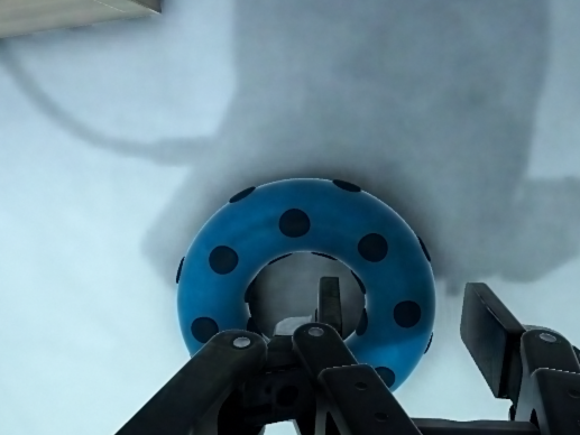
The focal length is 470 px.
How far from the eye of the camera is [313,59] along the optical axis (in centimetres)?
16.7

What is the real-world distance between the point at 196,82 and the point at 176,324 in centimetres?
9.9

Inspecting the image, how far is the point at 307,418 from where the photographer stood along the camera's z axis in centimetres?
12.1

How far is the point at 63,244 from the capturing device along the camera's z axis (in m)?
0.192

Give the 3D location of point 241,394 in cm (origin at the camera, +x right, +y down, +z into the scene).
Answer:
(-1.1, 4.2, 11.2)

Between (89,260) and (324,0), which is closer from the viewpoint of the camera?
(324,0)

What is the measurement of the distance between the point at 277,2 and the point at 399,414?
0.453 ft

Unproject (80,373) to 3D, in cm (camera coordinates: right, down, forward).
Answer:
(-9.0, 6.8, 20.8)

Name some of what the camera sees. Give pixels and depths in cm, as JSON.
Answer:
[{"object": "blue ring", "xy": [215, 298], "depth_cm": 16.3}]

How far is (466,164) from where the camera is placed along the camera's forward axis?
173 millimetres

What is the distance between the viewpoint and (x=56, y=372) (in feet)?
0.683

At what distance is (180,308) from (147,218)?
40mm

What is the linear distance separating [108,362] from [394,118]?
0.514 ft

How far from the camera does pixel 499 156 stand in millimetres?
172

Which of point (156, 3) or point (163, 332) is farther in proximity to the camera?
point (163, 332)

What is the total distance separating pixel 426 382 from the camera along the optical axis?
0.199 meters

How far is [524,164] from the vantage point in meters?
0.172

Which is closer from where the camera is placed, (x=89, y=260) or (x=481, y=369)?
(x=481, y=369)
